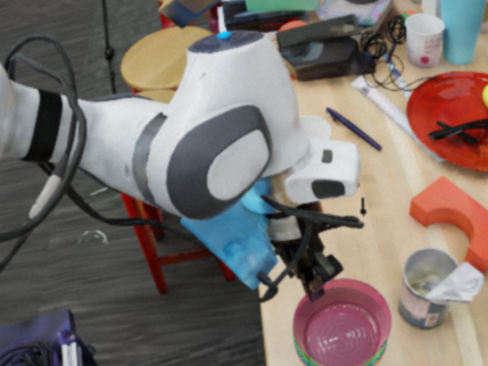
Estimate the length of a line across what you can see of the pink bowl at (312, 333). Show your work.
True size ≈ 11.9 cm
Edges: (308, 356), (376, 288)
Apparent size = √((376 - 308)² + (356 - 288)²) = 96 px
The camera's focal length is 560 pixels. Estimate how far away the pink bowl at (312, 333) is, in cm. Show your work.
Distance = focal length · true size / apparent size = 560 · 11.9 / 96 = 69.4 cm
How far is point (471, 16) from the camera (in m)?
0.871
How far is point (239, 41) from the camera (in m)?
0.447
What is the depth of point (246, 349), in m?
1.803
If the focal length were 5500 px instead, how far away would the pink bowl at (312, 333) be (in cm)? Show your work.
Distance = focal length · true size / apparent size = 5500 · 11.9 / 96 = 681.8 cm
